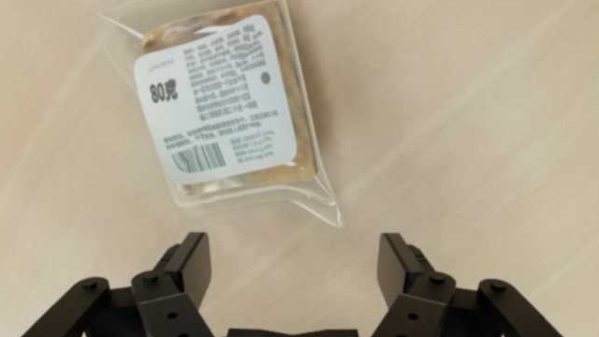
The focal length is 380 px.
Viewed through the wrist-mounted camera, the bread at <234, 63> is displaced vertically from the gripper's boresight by 7.6 cm up.
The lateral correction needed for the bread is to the left.
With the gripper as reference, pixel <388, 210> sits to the right.
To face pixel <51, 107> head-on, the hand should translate 16.1 cm to the left and 6.4 cm up.
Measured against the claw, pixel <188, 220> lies left.
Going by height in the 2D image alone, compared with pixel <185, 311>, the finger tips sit higher.
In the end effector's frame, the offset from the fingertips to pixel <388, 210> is 6.1 cm to the right, 1.1 cm down and 9.3 cm forward.
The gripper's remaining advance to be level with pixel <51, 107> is 8.3 cm.
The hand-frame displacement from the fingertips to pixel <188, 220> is 7.1 cm to the left, 1.9 cm down and 9.4 cm forward.
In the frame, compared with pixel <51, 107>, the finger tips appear lower.
